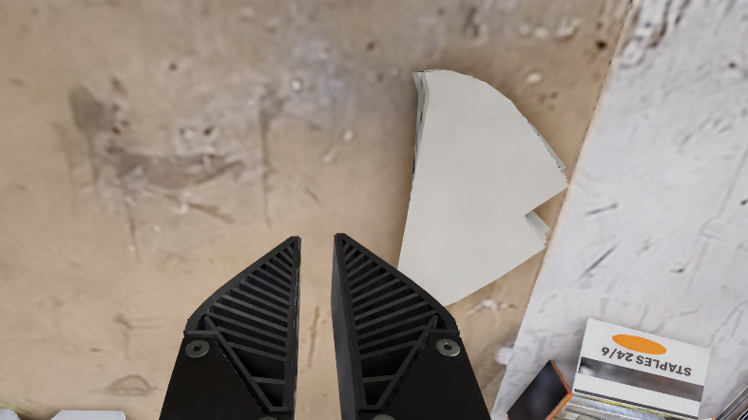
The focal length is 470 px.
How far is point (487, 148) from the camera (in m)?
0.17
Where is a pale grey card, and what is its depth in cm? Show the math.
Pixel: (497, 163)
Edges: (413, 183), (544, 201)
Span in the image = sqrt((544 - 413)**2 + (201 - 183)**2) = 132 px
Actual span ~ 5.1 cm
Depth = focal length * actual span / span in the image = 470 * 5.1 / 132 = 18.2 cm
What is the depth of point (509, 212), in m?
0.18
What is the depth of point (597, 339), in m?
0.22
